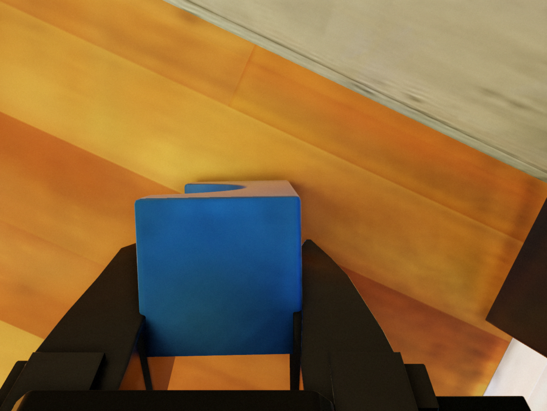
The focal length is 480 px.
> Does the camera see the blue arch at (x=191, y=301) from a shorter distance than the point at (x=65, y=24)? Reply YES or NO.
YES
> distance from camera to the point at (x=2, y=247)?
14.7 centimeters
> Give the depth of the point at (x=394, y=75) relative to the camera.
10.8 centimeters
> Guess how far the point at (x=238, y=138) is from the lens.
14.4 centimeters
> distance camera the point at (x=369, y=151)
14.4 centimeters
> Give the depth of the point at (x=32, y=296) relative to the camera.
14.9 centimeters
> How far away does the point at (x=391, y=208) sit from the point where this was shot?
14.6 centimeters
